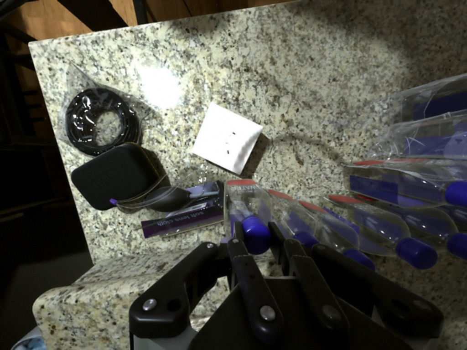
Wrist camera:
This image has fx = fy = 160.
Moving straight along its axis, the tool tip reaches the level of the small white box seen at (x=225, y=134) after 5.7 inches.
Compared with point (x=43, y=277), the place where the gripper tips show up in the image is higher.
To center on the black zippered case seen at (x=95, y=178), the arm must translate left.
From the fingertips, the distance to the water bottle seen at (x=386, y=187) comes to 9.3 inches.
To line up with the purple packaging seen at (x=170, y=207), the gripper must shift left.
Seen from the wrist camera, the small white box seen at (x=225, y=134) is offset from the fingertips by 1.1 inches to the left.
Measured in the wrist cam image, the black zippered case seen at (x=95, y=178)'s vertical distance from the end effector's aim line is 1.3 inches up.
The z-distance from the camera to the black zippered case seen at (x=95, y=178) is 11.2 inches.
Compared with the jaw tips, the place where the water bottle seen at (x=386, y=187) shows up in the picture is higher.
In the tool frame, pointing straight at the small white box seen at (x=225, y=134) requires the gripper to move up.
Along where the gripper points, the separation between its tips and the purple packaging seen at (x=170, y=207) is 4.5 inches.
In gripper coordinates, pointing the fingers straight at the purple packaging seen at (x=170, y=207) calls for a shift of 5.0 inches to the left and 0.5 inches down.
